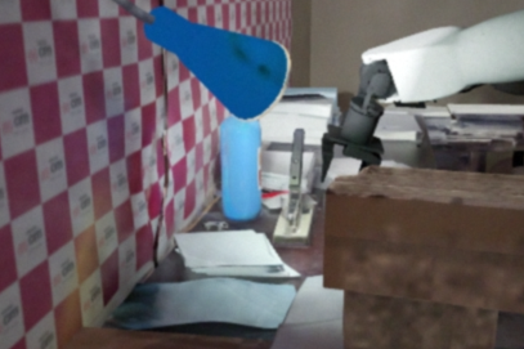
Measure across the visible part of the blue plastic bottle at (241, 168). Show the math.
Actual size ~ 7.5 cm
Edges: (221, 168), (261, 168)
Size in pixels = 261 - 221 = 40 px
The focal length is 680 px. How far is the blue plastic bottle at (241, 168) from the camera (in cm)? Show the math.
Distance from the camera = focal length * actual size / size in pixels = 680 * 7.5 / 40 = 127.5 cm
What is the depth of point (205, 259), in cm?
104.7
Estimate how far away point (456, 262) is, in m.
0.569
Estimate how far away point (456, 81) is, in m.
1.068
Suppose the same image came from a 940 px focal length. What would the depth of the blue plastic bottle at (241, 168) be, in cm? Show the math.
Distance from the camera = focal length * actual size / size in pixels = 940 * 7.5 / 40 = 176.2 cm
